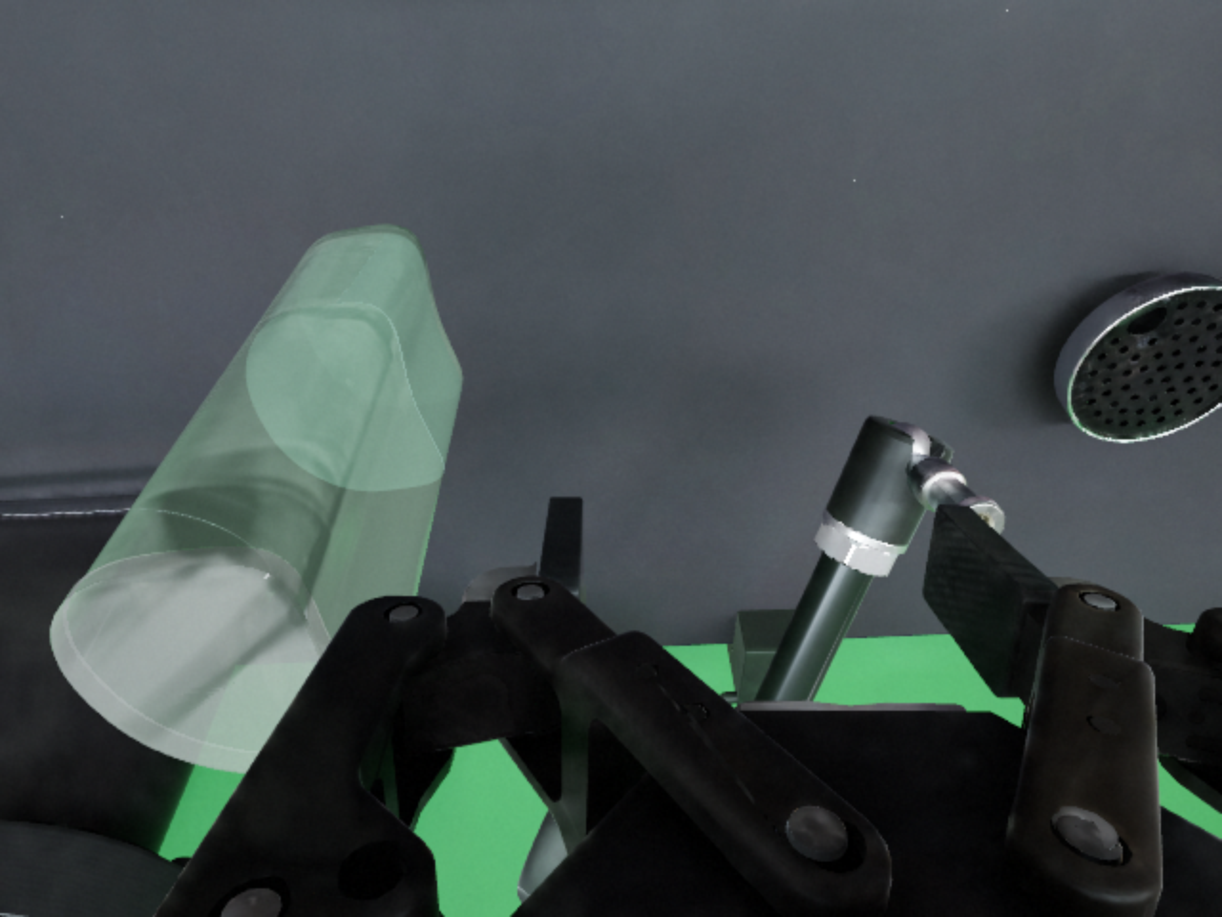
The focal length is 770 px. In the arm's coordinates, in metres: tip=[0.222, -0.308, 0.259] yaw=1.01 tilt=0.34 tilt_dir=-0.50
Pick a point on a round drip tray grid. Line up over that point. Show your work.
Round drip tray grid: pixel (1180, 388)
Where the gripper would land: (666, 173)
Offset right in the picture ≈ 0.260 m
Offset up in the picture ≈ -0.092 m
Picture right, in the arm's axes = (cos(yaw), sin(yaw)) = (cos(1.01), sin(1.01)) = (0.532, 0.847)
Picture up, in the arm's axes = (-sin(yaw), cos(yaw)) = (-0.847, 0.532)
Move = offset right · picture right + offset up · picture up = 0.260 · (0.532, 0.847) + (-0.092) · (-0.847, 0.532) = (0.216, 0.171) m
Target = tip + move = (0.222, -0.308) + (0.216, 0.171) = (0.438, -0.137) m
Distance to move = √(0.216² + 0.171²) = 0.275 m
Lined up already (within 0.02 m)? 0.275 ≥ 0.02, so no
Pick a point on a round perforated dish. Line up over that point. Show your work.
Round perforated dish: pixel (1112, 314)
Where the gripper would land: (666, 173)
Offset right in the picture ≈ 0.209 m
Offset up in the picture ≈ -0.052 m
Picture right, in the arm's axes = (cos(yaw), sin(yaw)) = (cos(1.01), sin(1.01)) = (0.532, 0.847)
Picture up, in the arm's axes = (-sin(yaw), cos(yaw)) = (-0.847, 0.532)
Move = offset right · picture right + offset up · picture up = 0.209 · (0.532, 0.847) + (-0.052) · (-0.847, 0.532) = (0.155, 0.149) m
Target = tip + move = (0.222, -0.308) + (0.155, 0.149) = (0.377, -0.159) m
Distance to move = √(0.155² + 0.149²) = 0.215 m
Lined up already (within 0.02 m)? 0.215 ≥ 0.02, so no
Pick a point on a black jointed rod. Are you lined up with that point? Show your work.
Black jointed rod: pixel (890, 512)
Where the gripper would land: (666, 173)
Offset right in the picture ≈ 0.067 m
Offset up in the picture ≈ -0.060 m
Picture right, in the arm's axes = (cos(yaw), sin(yaw)) = (cos(1.01), sin(1.01)) = (0.532, 0.847)
Picture up, in the arm's axes = (-sin(yaw), cos(yaw)) = (-0.847, 0.532)
Move = offset right · picture right + offset up · picture up = 0.067 · (0.532, 0.847) + (-0.060) · (-0.847, 0.532) = (0.086, 0.025) m
Target = tip + move = (0.222, -0.308) + (0.086, 0.025) = (0.308, -0.283) m
Distance to move = √(0.086² + 0.025²) = 0.090 m
Lined up (within 0.02 m)? 0.090 ≥ 0.02, so no
